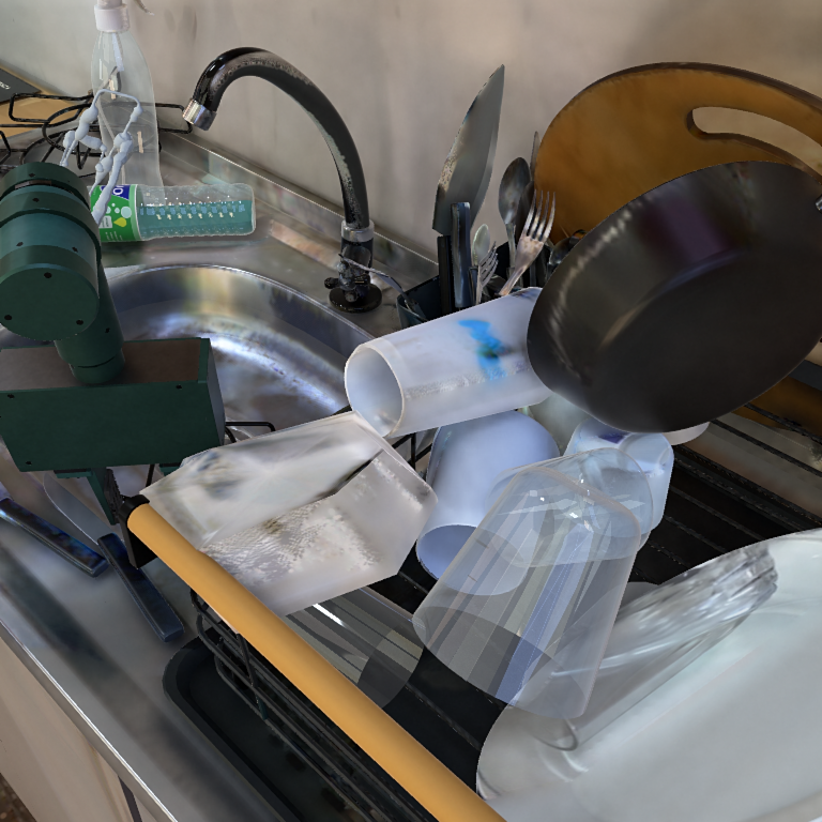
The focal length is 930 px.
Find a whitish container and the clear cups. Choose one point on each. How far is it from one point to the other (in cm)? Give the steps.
Whitish container: pixel (355, 513), depth ≈ 46.3 cm
Clear cups: pixel (573, 556), depth ≈ 45.5 cm
Gap in the image plane ≈ 10.8 cm
Depth gap = 46.3 - 45.5 = 0.8 cm
Total distance = √(gap in the image plane² + depth gap²) = √(10.8² + 0.8²) = 10.8 cm
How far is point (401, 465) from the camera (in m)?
0.50
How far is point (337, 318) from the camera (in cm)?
90.3
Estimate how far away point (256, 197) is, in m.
1.07
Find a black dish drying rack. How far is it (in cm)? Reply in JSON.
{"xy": [311, 680], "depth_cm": 38.5}
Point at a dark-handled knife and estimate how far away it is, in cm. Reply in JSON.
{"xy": [82, 514], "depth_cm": 68.2}
